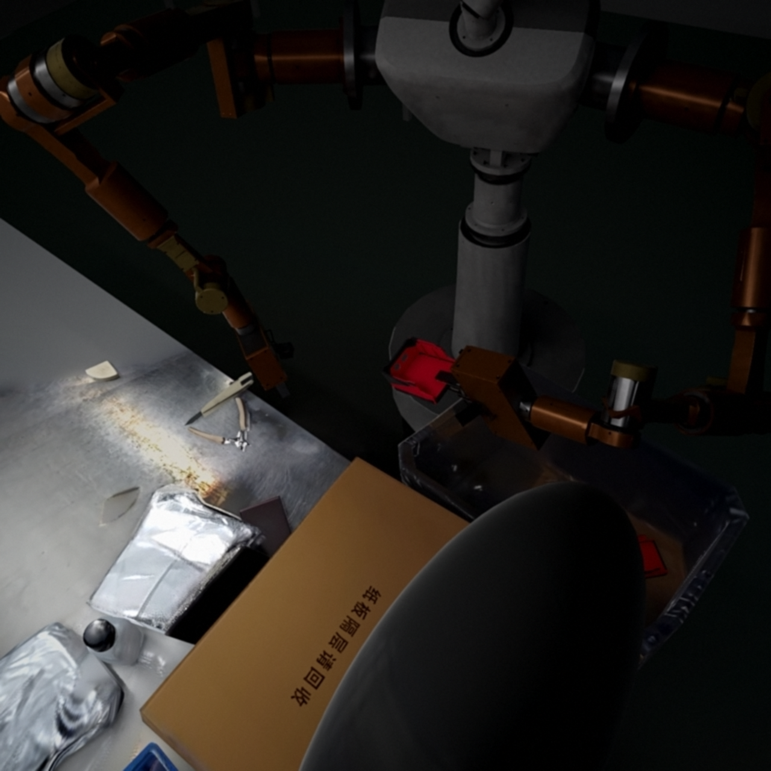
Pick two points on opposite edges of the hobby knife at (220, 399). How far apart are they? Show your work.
Physical size: about 15.9 cm
Edge pixels: (187, 425), (252, 376)
Size in the image = sqrt((252 - 187)^2 + (425 - 376)^2) = 81 px
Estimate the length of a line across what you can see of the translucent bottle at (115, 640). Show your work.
Physical size: about 7.5 cm
Edge pixels: (107, 663), (125, 618)
Size in the image = sqrt((125 - 107)^2 + (663 - 618)^2) = 48 px
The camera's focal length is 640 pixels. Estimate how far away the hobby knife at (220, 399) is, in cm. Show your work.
Distance = focal length * physical size / size in the image = 640 * 15.9 / 81 = 125.6 cm
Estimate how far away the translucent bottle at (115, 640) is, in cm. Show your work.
Distance = focal length * physical size / size in the image = 640 * 7.5 / 48 = 100.0 cm
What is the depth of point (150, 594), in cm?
99.2
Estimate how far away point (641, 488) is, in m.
1.238
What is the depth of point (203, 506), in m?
1.110
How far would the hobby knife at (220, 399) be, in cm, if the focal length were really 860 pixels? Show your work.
Distance = focal length * physical size / size in the image = 860 * 15.9 / 81 = 168.8 cm
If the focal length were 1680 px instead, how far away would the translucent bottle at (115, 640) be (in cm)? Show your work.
Distance = focal length * physical size / size in the image = 1680 * 7.5 / 48 = 262.5 cm
